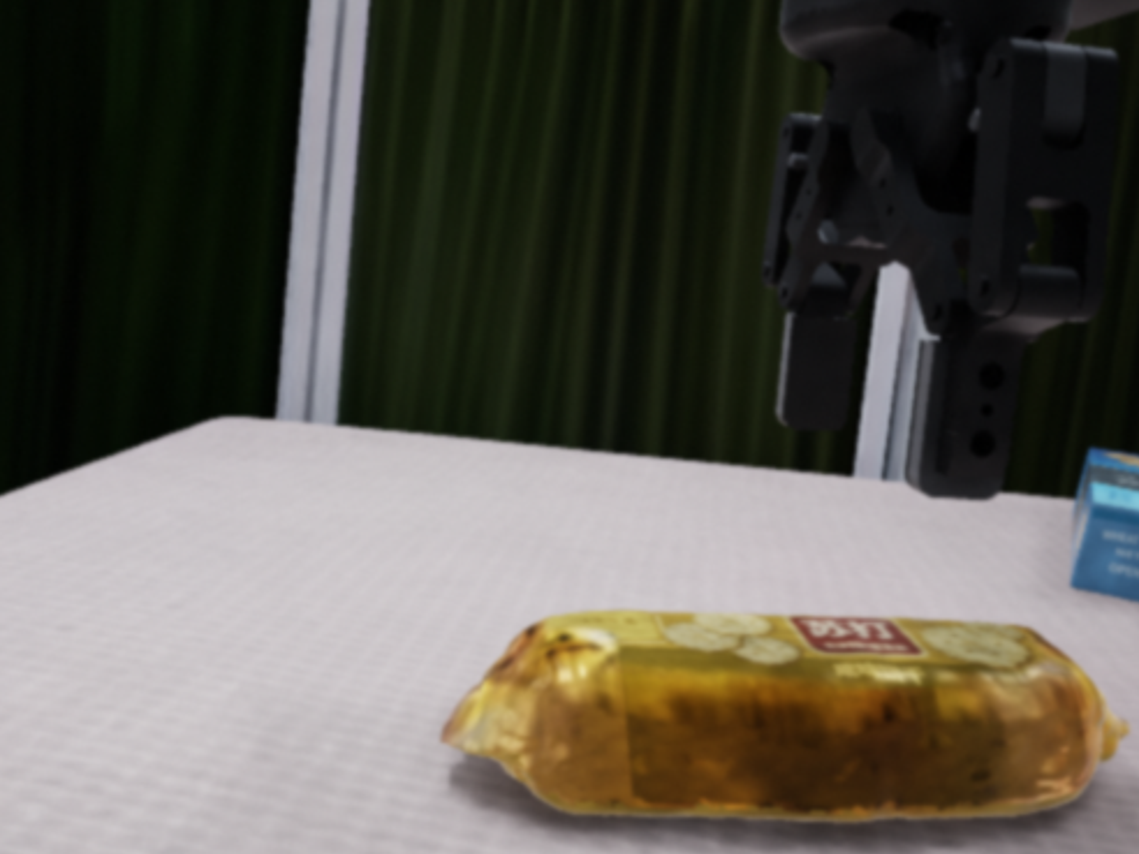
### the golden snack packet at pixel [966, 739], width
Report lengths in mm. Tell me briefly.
roughly 57 millimeters

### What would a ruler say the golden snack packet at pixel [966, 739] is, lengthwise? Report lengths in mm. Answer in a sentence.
It's 197 millimeters long.

